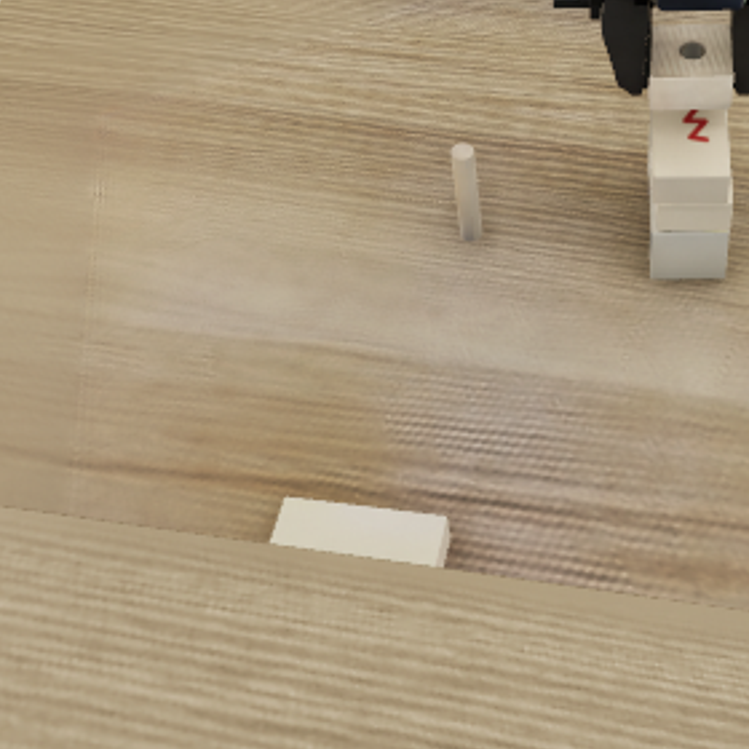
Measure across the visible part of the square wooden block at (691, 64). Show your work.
Physical size ≈ 3.3 cm
Edges: (691, 24), (691, 109)
Size in the image = 109 - 24 = 85 px
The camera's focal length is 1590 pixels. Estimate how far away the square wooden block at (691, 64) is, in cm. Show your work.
Distance from the camera = focal length × physical size / size in the image = 1590 × 3.3 / 85 = 61.7 cm
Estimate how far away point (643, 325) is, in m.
0.630
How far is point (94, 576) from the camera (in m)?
0.423
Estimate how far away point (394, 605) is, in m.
0.413
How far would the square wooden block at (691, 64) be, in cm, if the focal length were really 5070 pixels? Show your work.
Distance from the camera = focal length × physical size / size in the image = 5070 × 3.3 / 85 = 196.8 cm
